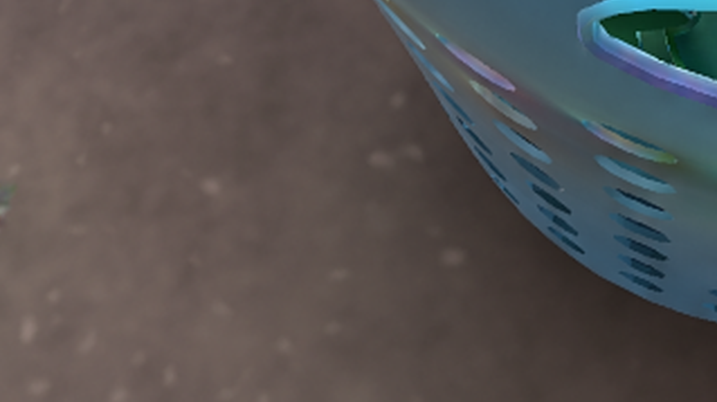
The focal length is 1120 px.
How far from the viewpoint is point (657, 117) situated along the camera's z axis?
0.188 meters

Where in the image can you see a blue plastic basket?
(619,218)

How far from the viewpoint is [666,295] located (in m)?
0.412

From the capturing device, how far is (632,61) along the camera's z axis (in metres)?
0.163

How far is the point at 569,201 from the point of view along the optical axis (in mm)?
336

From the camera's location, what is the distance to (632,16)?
29.4 cm

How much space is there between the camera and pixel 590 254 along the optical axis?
16.22 inches
